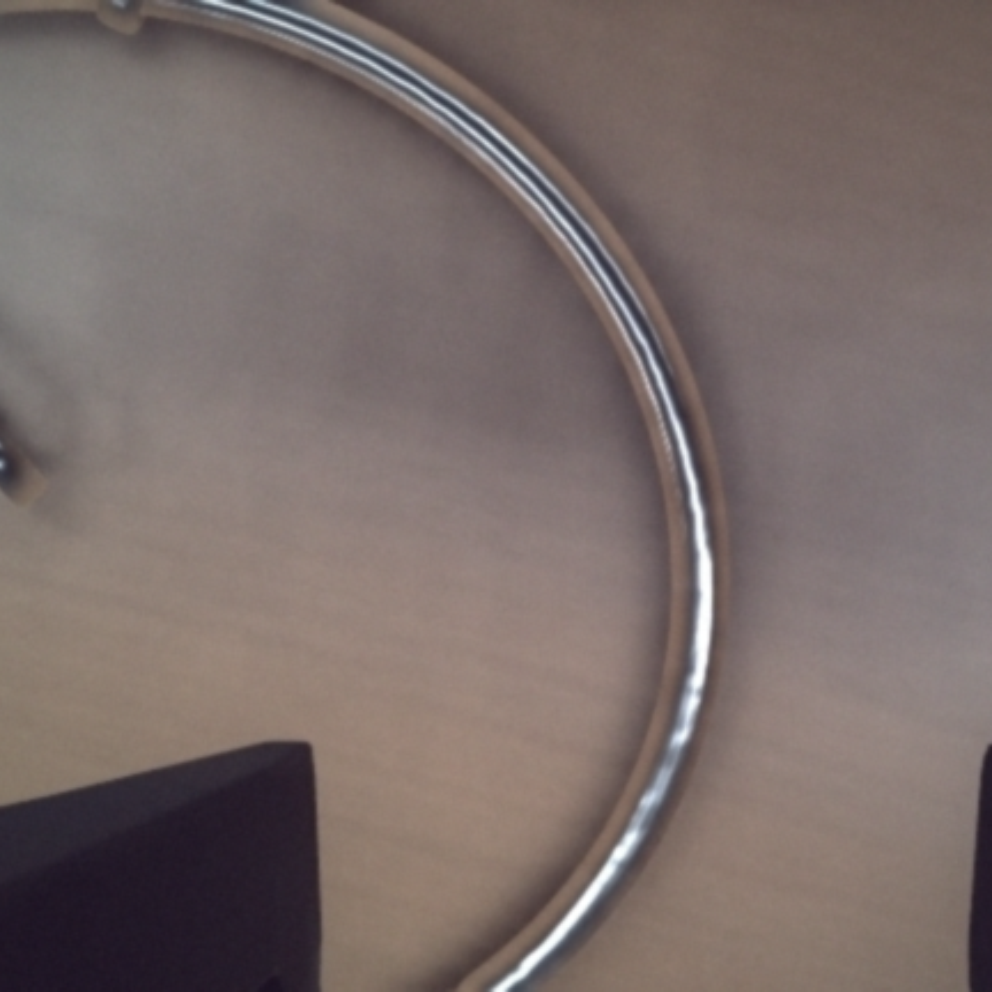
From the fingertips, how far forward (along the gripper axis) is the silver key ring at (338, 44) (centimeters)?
3.7 centimeters.
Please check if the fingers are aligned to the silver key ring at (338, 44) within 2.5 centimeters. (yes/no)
No.
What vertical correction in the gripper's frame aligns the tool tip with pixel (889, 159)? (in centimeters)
Up: 3.1 centimeters.
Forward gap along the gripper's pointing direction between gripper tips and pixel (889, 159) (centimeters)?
4.0 centimeters.
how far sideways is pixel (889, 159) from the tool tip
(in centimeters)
Right: 1.8 centimeters.
